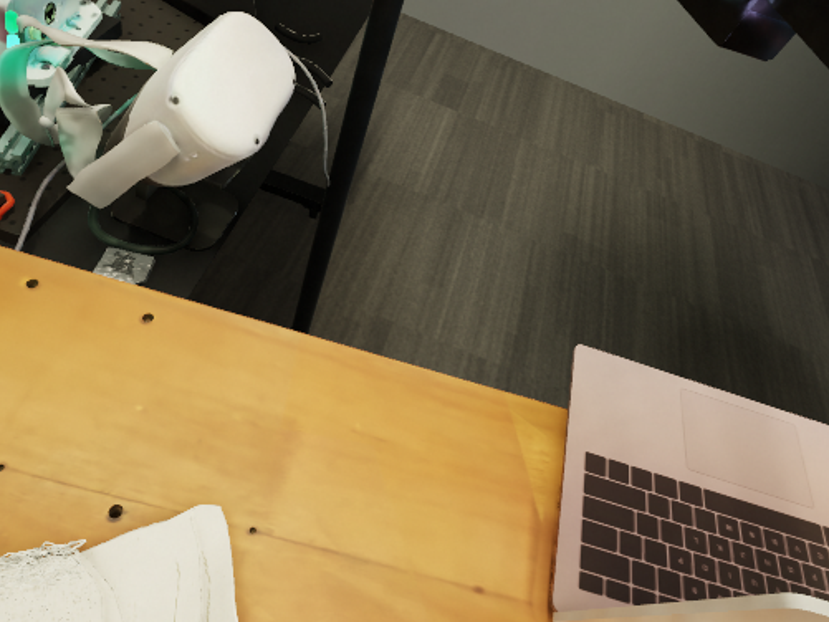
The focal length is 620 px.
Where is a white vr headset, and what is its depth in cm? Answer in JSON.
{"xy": [220, 90], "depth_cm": 49.1}
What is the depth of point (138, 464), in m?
0.378
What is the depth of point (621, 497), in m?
0.443
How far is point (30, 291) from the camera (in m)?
0.431
